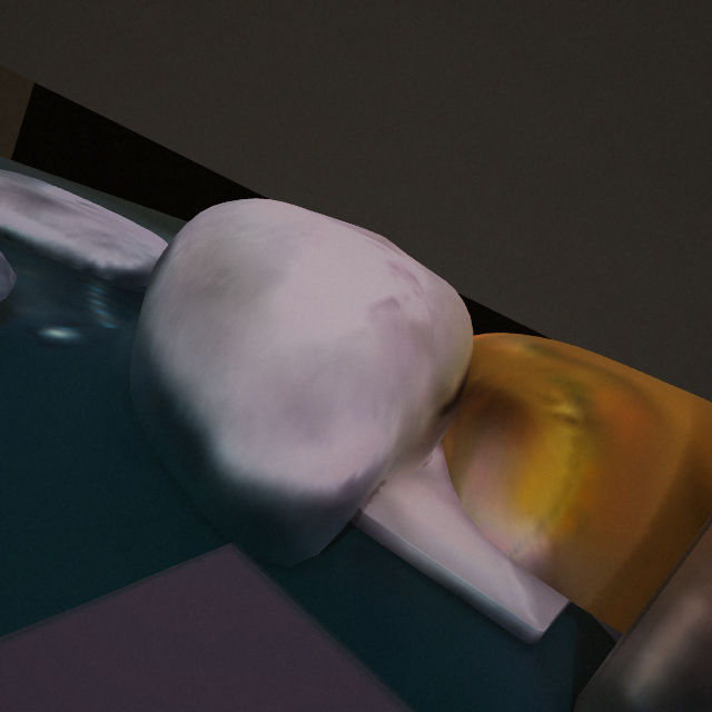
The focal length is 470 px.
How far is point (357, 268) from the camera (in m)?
0.199
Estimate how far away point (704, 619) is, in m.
0.148
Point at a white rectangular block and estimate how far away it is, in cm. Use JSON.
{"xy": [417, 516], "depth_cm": 25.6}
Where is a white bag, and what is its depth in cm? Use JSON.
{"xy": [328, 359], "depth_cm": 17.3}
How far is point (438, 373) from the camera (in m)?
0.269
